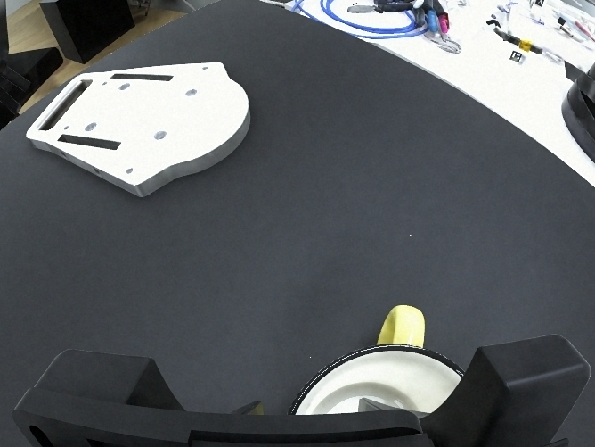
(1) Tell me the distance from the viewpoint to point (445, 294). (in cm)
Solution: 25.2 centimeters
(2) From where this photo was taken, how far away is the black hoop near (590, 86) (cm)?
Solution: 34.9 centimeters
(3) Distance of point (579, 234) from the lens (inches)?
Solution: 10.9 inches
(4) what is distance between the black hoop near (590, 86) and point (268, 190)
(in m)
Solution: 0.463 meters
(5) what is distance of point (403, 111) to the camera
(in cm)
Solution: 36.2 centimeters
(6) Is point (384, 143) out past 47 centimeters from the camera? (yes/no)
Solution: no
